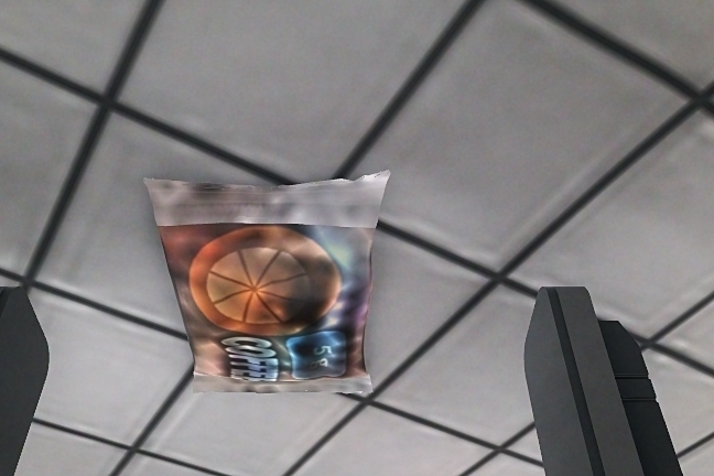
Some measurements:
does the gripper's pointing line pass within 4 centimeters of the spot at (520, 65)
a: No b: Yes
a
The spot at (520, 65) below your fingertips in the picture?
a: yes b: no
b
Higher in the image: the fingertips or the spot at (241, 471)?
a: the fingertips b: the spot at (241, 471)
a
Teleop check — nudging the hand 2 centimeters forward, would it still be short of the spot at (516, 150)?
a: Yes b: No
b
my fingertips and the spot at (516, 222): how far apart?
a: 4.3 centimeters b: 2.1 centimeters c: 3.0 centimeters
a
